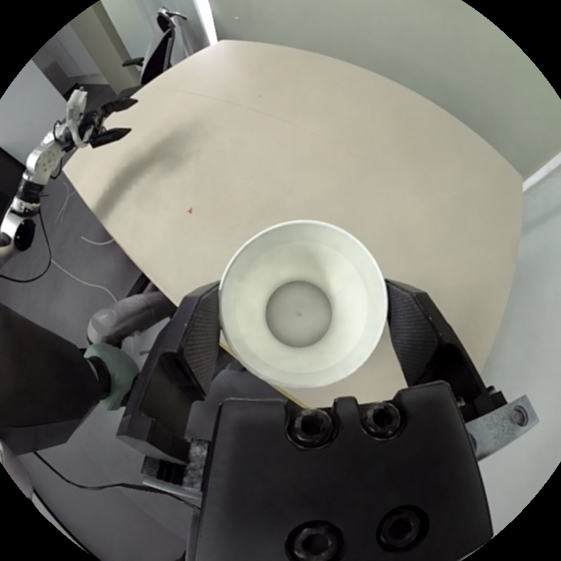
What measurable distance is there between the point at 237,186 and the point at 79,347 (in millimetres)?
1615

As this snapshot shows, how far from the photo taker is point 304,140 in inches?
14.80

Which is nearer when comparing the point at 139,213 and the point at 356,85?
the point at 139,213

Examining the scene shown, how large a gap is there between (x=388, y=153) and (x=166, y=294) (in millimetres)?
470

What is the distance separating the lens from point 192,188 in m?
0.366

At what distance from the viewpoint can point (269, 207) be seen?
34.9cm

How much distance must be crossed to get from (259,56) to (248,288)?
0.784m

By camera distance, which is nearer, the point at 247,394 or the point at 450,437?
the point at 450,437

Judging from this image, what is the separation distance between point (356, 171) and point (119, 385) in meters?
0.595

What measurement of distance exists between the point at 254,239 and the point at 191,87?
0.676m

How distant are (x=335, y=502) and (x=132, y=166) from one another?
0.576 meters

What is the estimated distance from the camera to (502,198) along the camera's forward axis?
33.5 centimetres

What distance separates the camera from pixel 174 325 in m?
0.064

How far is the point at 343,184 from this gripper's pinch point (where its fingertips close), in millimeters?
309

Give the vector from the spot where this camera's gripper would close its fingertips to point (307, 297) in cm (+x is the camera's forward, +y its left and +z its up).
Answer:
(6.3, -1.0, -0.9)

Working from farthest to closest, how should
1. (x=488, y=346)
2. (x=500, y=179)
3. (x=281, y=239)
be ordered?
(x=500, y=179) → (x=488, y=346) → (x=281, y=239)

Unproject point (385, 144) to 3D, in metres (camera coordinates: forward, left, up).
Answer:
(0.368, -0.208, 0.270)

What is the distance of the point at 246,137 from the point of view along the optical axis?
38.5 centimetres

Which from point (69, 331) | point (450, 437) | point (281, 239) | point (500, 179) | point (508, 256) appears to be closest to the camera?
point (450, 437)

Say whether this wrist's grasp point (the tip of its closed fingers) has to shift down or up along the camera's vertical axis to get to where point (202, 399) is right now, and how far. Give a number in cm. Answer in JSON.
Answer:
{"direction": "down", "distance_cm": 3.8}

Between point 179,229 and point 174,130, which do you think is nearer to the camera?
point 179,229

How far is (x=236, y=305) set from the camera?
0.111 m

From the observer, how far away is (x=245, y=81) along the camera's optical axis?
437 millimetres

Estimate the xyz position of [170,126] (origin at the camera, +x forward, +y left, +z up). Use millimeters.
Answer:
(414, 259, 364)

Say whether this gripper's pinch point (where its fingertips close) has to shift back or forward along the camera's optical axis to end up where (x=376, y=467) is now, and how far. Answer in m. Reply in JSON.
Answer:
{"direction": "back", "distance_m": 0.088}

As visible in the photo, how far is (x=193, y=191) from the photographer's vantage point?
1.197 ft

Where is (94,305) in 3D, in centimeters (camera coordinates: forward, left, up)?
(115.0, 120.9, -16.4)
